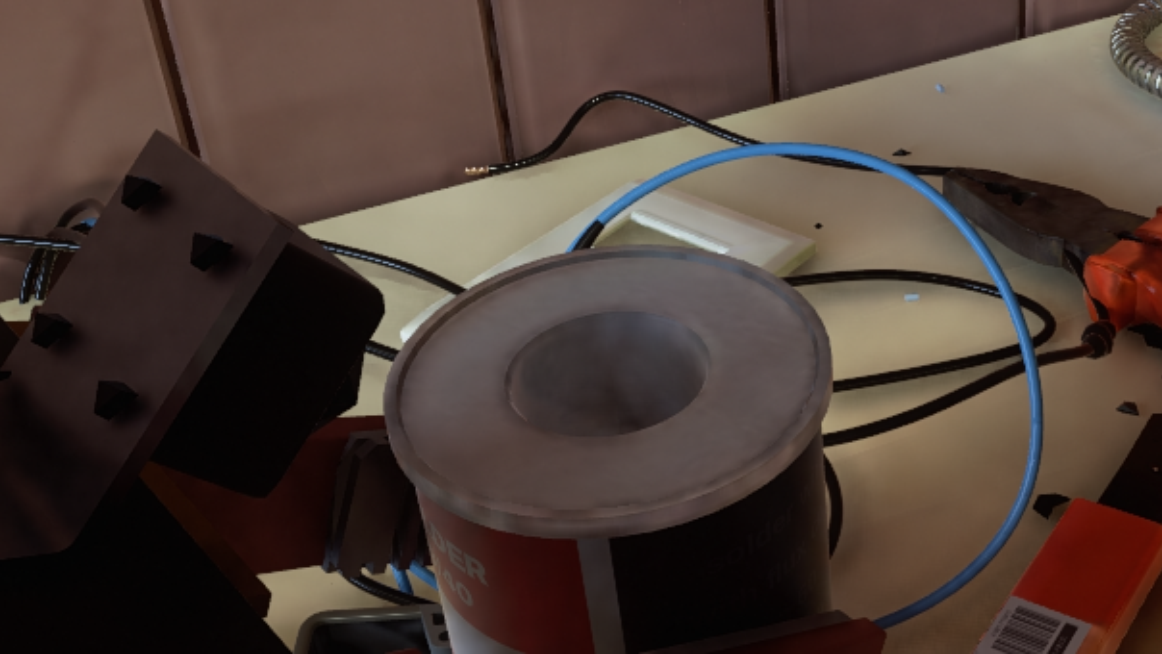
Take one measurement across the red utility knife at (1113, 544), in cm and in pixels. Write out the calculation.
Real size ≈ 2.7 cm
Endpoints: (1063, 512), (1157, 574)
Size in pixels = √((1157 - 1063)² + (574 - 512)²) = 113 px
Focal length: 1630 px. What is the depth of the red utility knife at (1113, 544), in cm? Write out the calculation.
Depth = focal length · real size / size in pixels = 1630 · 2.7 / 113 = 38.9 cm
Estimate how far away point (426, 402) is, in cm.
19.8
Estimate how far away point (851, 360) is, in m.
0.506
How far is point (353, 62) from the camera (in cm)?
58.8
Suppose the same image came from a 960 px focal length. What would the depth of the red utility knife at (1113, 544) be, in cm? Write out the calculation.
Depth = focal length · real size / size in pixels = 960 · 2.7 / 113 = 22.9 cm
